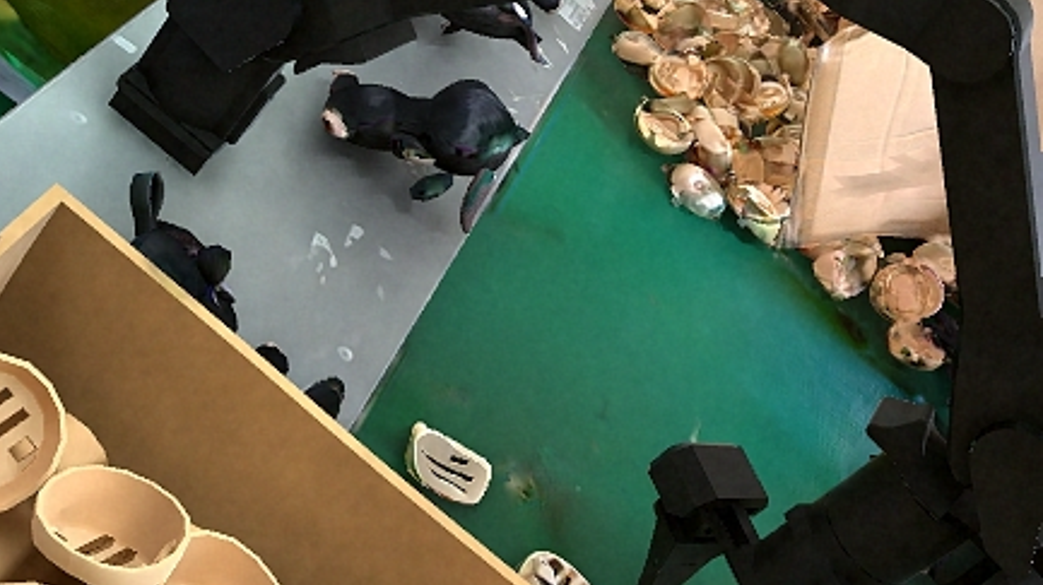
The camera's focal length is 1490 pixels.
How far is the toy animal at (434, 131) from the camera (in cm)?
95.9
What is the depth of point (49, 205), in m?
0.550
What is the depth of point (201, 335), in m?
0.567
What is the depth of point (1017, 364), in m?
0.647
